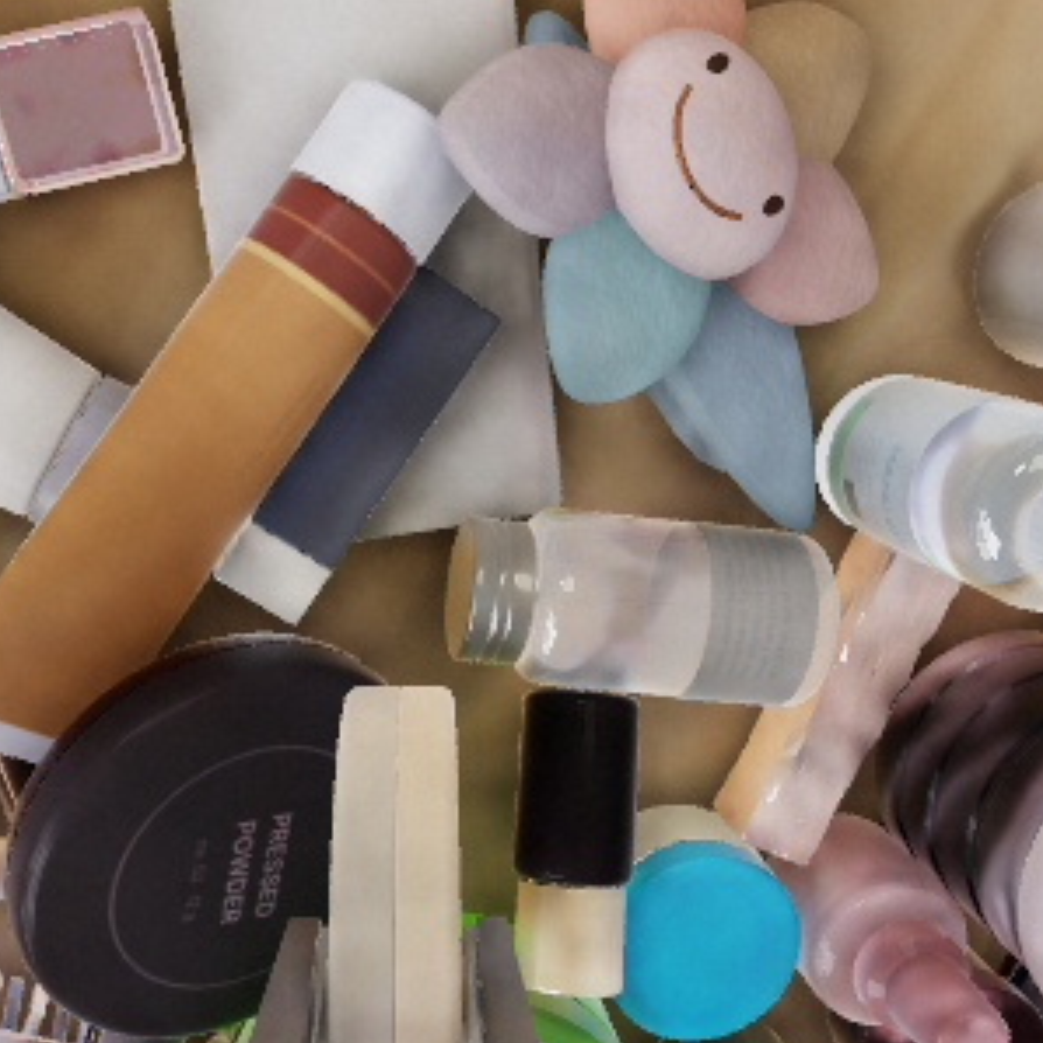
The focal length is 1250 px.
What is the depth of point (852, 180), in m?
0.286
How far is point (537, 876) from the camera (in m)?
0.273
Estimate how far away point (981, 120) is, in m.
0.287
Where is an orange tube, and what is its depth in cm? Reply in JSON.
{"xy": [292, 341], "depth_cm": 23.1}
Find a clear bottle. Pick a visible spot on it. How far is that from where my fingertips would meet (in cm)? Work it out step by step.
Where the fingertips would meet: at (398, 971), depth ≈ 17.8 cm
Clear bottle: at (673, 600), depth ≈ 26.0 cm
Forward = object depth − fingertip depth = 26.0 − 17.8 = 8.2 cm
Right of the fingertips ≈ 5.6 cm
Down from the fingertips ≈ -4.6 cm
Total distance = √(forward² + right² + down²) = √(8.2² + 5.6² + (-4.6)²) = 10.9 cm
